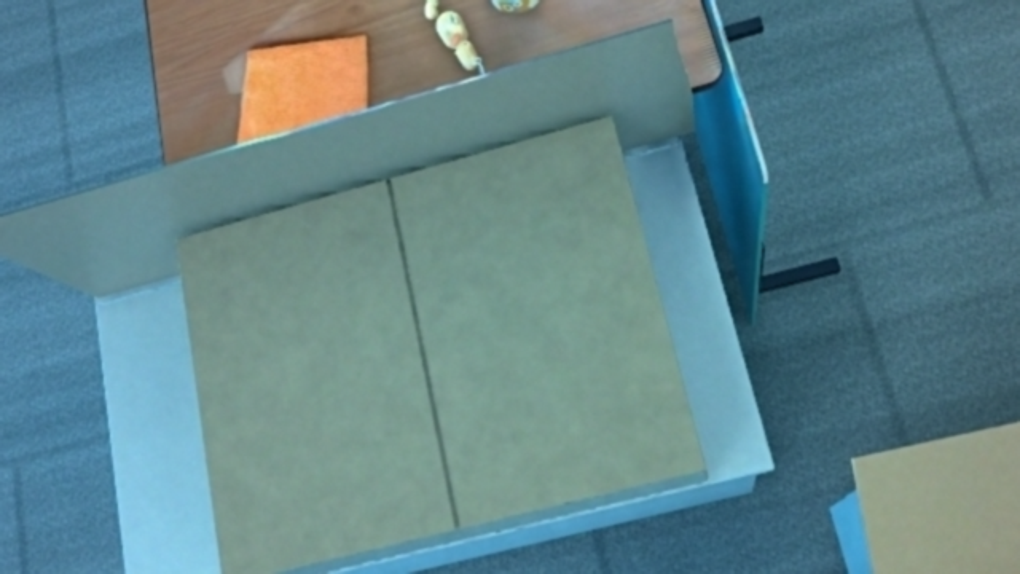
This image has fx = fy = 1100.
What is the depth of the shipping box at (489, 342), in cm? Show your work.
Physical span ~ 49.8 cm
Endpoints: (201, 420), (661, 297)
Span in the image = sqrt((661 - 201)**2 + (420 - 297)**2) = 476 px
Distance = focal length * physical span / span in the image = 1100 * 49.8 / 476 = 115.1 cm
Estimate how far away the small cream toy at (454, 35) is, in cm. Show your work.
Physical span ~ 7.2 cm
Endpoints: (443, 12), (471, 70)
Span in the image = sqrt((471 - 443)**2 + (70 - 12)**2) = 64 px
Distance = focal length * physical span / span in the image = 1100 * 7.2 / 64 = 123.8 cm
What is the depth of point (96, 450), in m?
1.974
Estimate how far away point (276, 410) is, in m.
1.154
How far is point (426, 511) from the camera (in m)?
1.097
